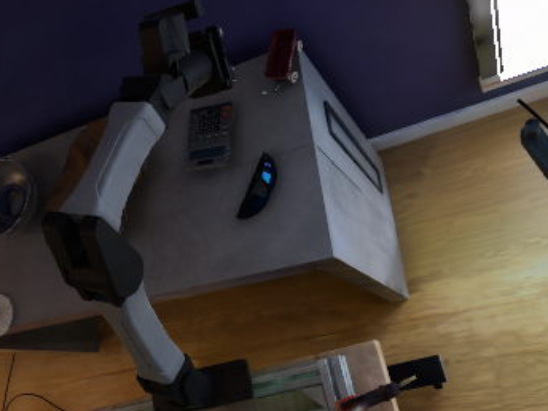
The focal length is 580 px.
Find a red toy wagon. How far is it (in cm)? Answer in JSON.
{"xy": [277, 46], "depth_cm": 114.0}
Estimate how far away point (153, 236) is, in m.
1.232
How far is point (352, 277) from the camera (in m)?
1.260
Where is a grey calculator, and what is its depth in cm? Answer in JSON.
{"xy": [203, 129], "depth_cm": 120.1}
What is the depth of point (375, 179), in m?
1.618
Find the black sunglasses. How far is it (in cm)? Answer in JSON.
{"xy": [252, 201], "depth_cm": 109.6}
